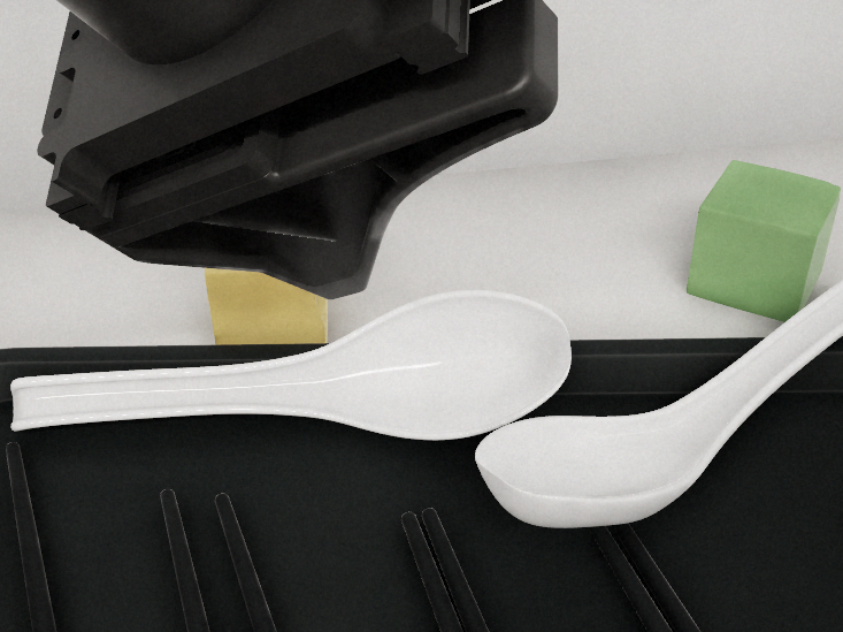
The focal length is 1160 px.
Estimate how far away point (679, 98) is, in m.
0.425
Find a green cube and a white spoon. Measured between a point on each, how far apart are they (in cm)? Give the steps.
Green cube: at (738, 257), depth ≈ 35.4 cm
White spoon: at (479, 344), depth ≈ 32.5 cm
Difference in the image plane ≈ 8.8 cm
Depth difference = 35.4 − 32.5 = 2.9 cm
Total distance = √(difference in the image plane² + depth difference²) = √(8.8² + 2.9²) = 9.3 cm
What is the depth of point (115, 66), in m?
0.215
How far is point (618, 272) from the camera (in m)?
0.383
